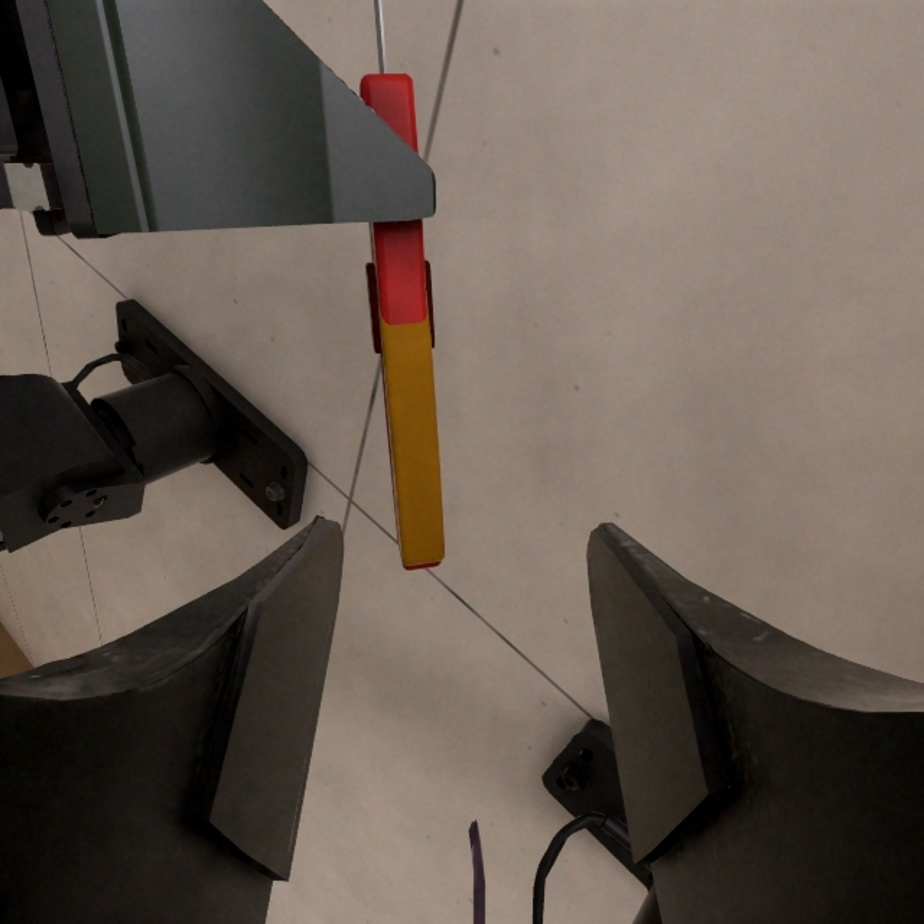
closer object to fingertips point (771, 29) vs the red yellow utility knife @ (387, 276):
red yellow utility knife @ (387, 276)
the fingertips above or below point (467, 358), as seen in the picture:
below
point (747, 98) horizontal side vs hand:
right
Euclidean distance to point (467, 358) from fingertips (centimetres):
16.1
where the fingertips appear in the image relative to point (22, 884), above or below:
above
